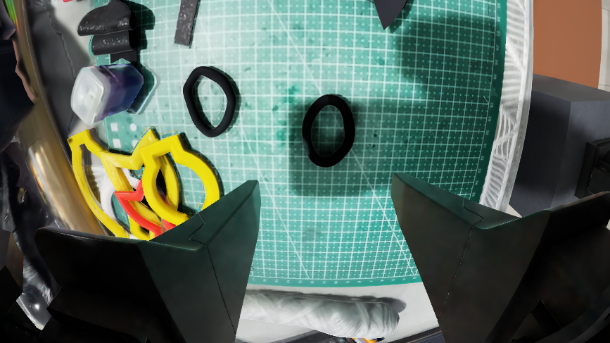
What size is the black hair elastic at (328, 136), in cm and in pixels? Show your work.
True size ≈ 4.7 cm
Edge pixels: (328, 94), (328, 167)
Size in pixels = 167 - 94 = 73 px
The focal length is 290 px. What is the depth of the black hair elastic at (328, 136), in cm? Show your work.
Distance from the camera = focal length * true size / size in pixels = 290 * 4.7 / 73 = 18.7 cm
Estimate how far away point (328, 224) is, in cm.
20.7
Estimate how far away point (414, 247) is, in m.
0.088
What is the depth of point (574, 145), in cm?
18.7
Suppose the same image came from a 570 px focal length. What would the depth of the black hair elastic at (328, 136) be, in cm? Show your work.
Distance from the camera = focal length * true size / size in pixels = 570 * 4.7 / 73 = 36.7 cm
